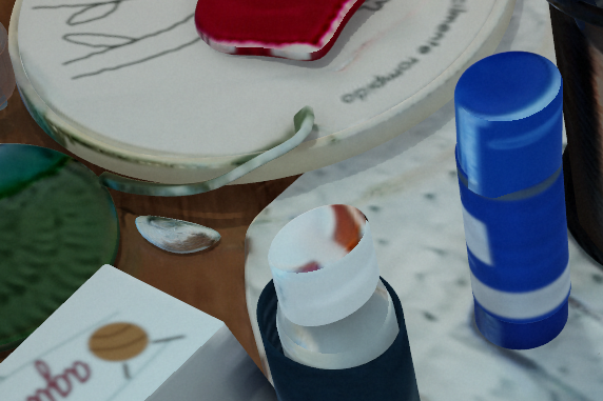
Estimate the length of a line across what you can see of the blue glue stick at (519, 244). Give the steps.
Real span ≈ 2.6 cm
Endpoints: (467, 248), (567, 241)
Span in pixels = sqrt((567 - 467)^2 + (248 - 241)^2) = 100 px
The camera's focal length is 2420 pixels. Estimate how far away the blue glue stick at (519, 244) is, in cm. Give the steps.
Distance from the camera = focal length * real span / span in pixels = 2420 * 2.6 / 100 = 62.9 cm
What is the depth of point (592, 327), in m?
0.650
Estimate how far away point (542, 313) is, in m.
0.634
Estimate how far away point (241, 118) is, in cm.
70.2
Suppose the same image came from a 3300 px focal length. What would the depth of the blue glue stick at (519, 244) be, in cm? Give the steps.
Distance from the camera = focal length * real span / span in pixels = 3300 * 2.6 / 100 = 85.8 cm
